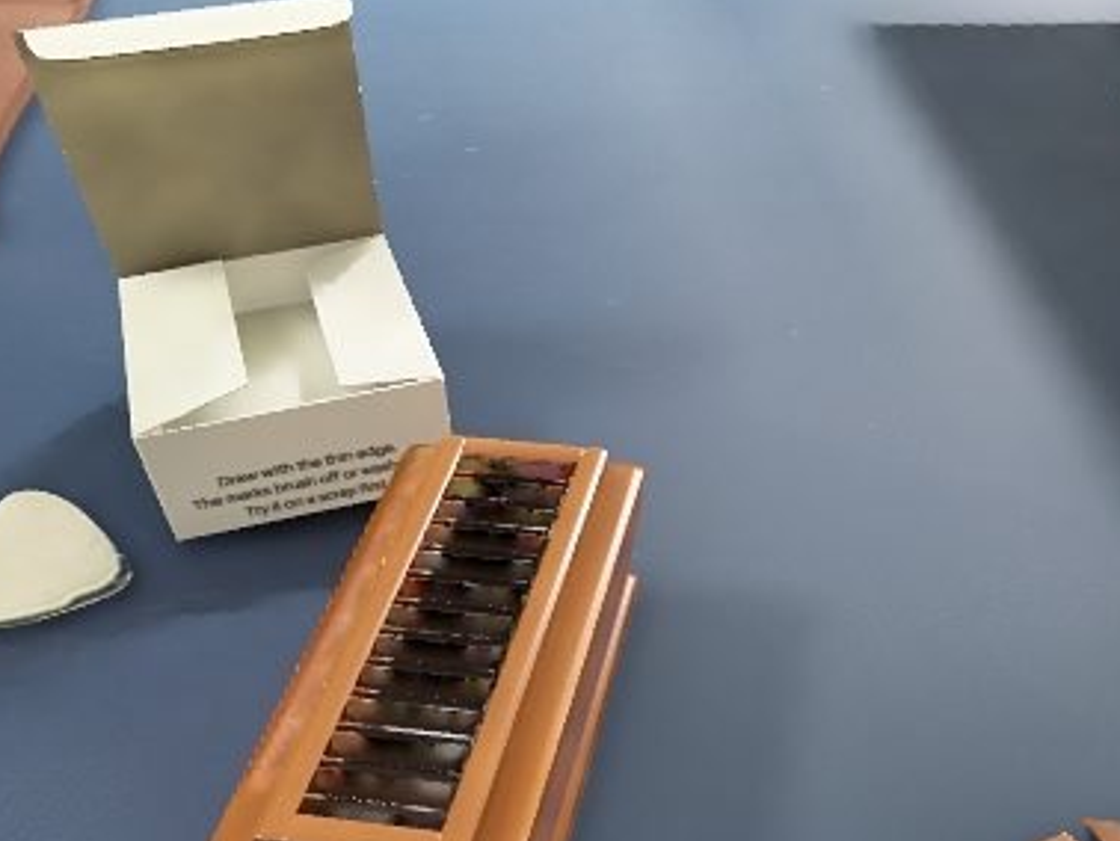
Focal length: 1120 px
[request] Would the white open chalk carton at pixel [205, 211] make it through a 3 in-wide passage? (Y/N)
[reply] N
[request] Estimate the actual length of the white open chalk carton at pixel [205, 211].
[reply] 5.9 in
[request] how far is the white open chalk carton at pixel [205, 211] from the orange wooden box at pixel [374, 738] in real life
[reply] 9.1 in
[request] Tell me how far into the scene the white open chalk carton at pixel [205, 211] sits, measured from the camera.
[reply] 14.9 in
